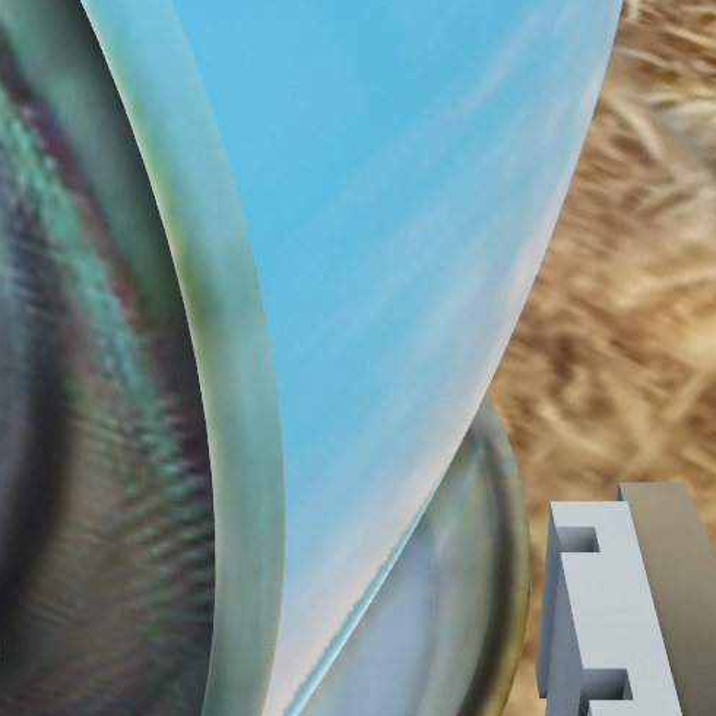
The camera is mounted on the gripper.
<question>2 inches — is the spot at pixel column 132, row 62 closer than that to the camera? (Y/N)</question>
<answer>N</answer>
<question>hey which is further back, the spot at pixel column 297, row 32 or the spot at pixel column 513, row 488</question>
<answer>the spot at pixel column 513, row 488</answer>
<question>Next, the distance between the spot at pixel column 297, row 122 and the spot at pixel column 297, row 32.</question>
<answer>0.2 inches</answer>
